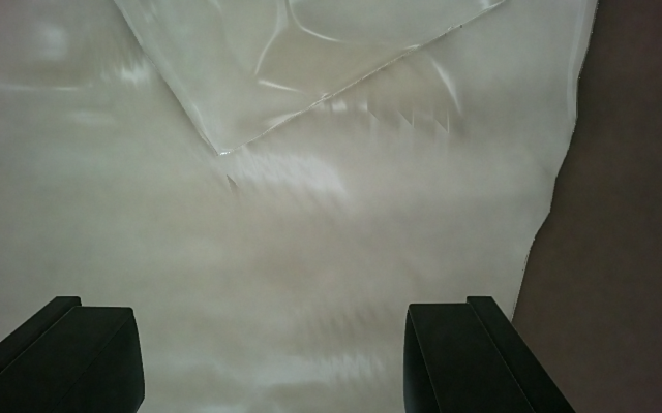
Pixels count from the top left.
Could you tell me how far apart point x=514, y=224 and point x=545, y=48 really are? I need it in centimetres. Roughly is fine. Don't use digits.
Answer:
ten centimetres
What's the depth of point x=514, y=224 in this frame? I need it in centimetres. Roughly is fine. Don't use digits.
Answer:
twenty-five centimetres
How far does point x=348, y=158 sit from point x=296, y=137? I need it in centimetres. Roughly is fine. Don't use digits.
Answer:
three centimetres
Is point x=545, y=48 nearer the camera than point x=370, y=230, or is it the reverse?
Answer:
point x=545, y=48
Compare point x=288, y=347 with point x=348, y=158: which one is closer to the camera?
Answer:
point x=348, y=158
What's the as-the-crow-flies distance from point x=370, y=230 to point x=288, y=347? I need it in centimetres. Roughly is fine. Don't use digits.
Answer:
ten centimetres
How far into the scene is point x=594, y=241, counting from the camera? I need it in centimetres. Roughly is fine. Don't use digits.
Answer:
twenty-six centimetres
